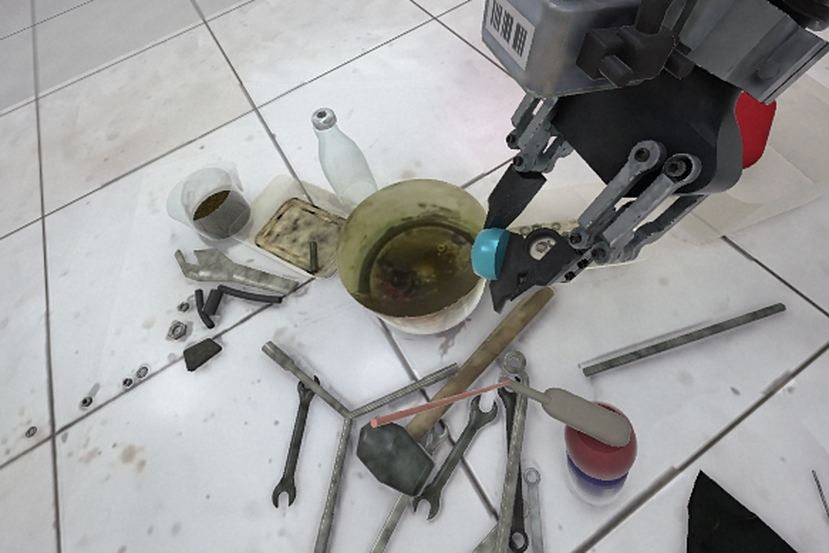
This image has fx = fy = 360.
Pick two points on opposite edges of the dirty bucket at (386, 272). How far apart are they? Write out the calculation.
Real size ≈ 17.1 cm
Opposite edges: (409, 332), (412, 179)
Size in pixels = √((412 - 409)² + (332 - 179)²) = 153 px
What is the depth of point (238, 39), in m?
0.776
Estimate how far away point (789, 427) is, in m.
0.327
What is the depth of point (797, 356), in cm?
35.3
